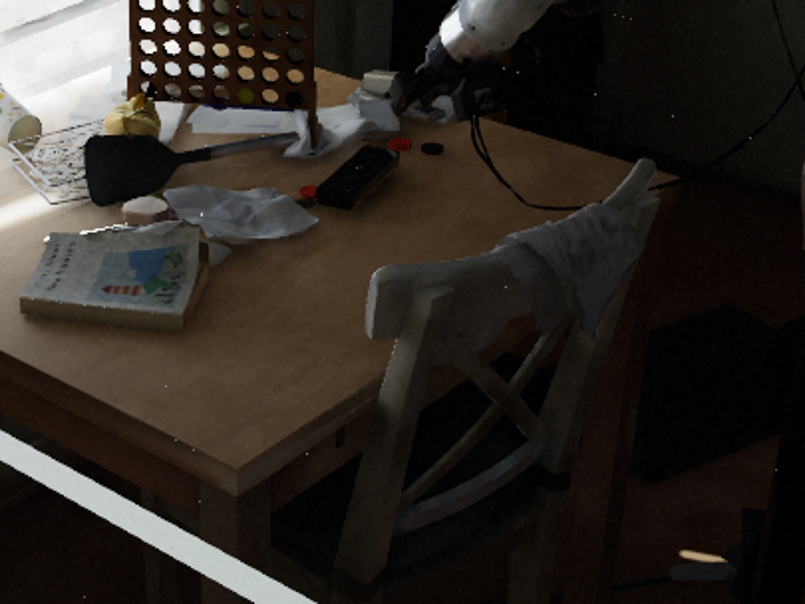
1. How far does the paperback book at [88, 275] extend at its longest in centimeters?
Probably 20 cm.
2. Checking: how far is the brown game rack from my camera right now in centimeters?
Maybe 228 cm.
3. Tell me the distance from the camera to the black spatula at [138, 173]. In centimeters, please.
It's 223 cm away.
